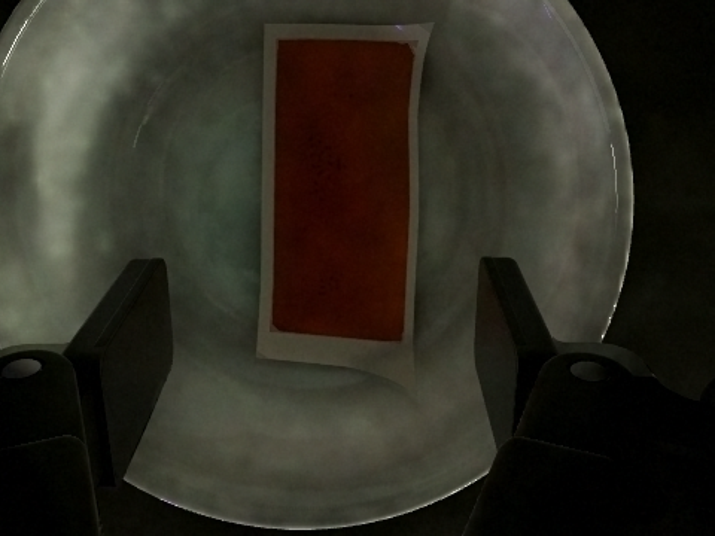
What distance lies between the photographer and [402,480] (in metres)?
0.151

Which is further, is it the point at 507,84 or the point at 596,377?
the point at 507,84

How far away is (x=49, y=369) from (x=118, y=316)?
0.019m

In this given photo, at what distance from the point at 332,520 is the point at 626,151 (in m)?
0.087

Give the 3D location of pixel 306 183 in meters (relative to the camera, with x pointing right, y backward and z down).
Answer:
(-0.012, -0.174, -0.019)

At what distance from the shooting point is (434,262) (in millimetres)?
185

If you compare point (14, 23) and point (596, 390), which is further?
point (14, 23)

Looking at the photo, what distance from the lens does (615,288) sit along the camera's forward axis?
14.0 centimetres

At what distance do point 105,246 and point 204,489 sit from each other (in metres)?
0.059

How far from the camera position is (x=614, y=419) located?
8.5cm

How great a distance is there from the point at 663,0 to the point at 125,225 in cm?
13.5

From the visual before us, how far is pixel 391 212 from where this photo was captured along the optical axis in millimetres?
176

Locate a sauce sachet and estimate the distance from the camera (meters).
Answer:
(309,171), 0.173 meters

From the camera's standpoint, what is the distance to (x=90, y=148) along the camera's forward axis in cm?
16.5

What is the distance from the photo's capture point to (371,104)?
171mm

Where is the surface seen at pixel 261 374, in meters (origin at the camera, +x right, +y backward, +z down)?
(-0.023, -0.184, 0.025)

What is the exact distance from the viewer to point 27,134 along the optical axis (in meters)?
0.143
